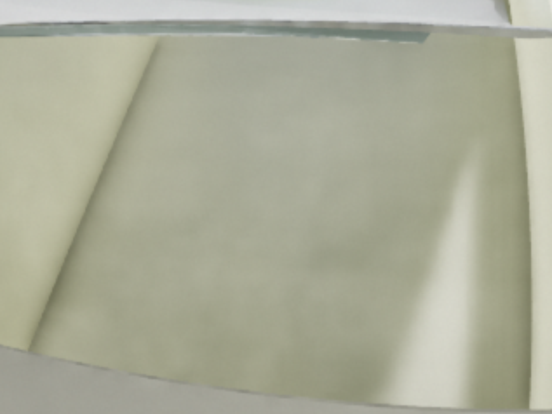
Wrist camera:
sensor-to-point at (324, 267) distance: 33.0 centimetres
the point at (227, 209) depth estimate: 36.3 centimetres
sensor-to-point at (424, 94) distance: 37.9 centimetres
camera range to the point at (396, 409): 12.0 centimetres
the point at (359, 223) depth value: 34.0 centimetres
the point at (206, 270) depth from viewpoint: 34.3 centimetres
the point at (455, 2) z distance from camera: 33.0 centimetres
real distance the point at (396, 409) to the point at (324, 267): 21.0 centimetres
